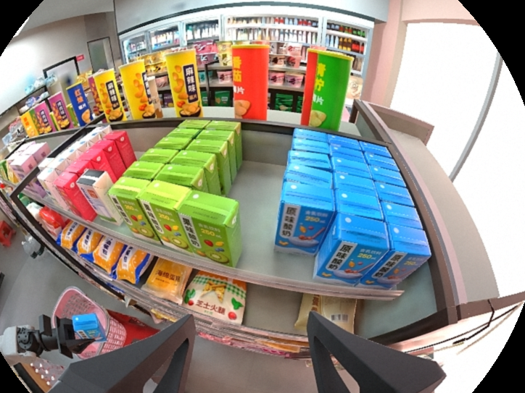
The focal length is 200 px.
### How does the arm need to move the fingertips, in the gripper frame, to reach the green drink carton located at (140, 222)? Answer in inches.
left 6.5 inches, up 0.3 inches, forward 6.7 inches

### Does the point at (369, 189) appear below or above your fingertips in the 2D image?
above

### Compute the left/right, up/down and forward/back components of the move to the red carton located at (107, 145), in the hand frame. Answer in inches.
left 12.4 inches, up 5.8 inches, forward 11.0 inches

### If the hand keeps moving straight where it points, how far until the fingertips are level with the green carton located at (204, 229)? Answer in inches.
roughly 4.8 inches

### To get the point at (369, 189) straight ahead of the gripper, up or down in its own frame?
up

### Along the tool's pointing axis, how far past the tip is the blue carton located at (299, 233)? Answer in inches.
roughly 6.3 inches

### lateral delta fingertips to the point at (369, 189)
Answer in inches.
right 6.3 inches

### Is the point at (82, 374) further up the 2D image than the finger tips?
no

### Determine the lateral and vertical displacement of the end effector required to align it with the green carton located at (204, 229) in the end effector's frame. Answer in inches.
left 2.1 inches, up 0.6 inches

